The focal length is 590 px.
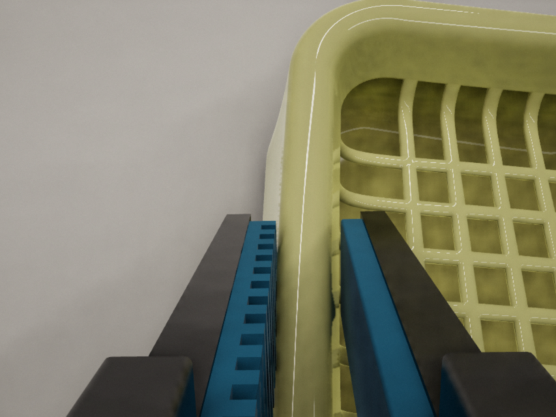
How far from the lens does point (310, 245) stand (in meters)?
0.085

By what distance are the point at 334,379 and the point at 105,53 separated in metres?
0.102

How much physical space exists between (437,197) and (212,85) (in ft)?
0.197

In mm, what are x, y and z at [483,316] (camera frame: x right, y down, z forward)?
(35, 18, 100)

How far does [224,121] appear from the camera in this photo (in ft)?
0.457

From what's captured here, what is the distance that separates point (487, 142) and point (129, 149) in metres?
0.077

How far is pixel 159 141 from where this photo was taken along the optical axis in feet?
0.441

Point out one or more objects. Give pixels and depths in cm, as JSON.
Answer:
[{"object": "light green soap dish", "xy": [306, 268], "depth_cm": 8.3}]

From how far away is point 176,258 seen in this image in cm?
12.1

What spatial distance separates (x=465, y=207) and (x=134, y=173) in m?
0.070

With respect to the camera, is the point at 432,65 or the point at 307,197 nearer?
the point at 307,197

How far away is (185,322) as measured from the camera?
5.4 centimetres

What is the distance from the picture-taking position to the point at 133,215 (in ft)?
0.409

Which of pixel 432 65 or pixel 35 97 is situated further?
pixel 35 97

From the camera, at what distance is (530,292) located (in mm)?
124

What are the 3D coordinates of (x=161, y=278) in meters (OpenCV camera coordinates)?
(-0.024, 0.014, 0.119)

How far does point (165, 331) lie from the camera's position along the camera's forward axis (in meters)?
0.053

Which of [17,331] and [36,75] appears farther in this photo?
[36,75]
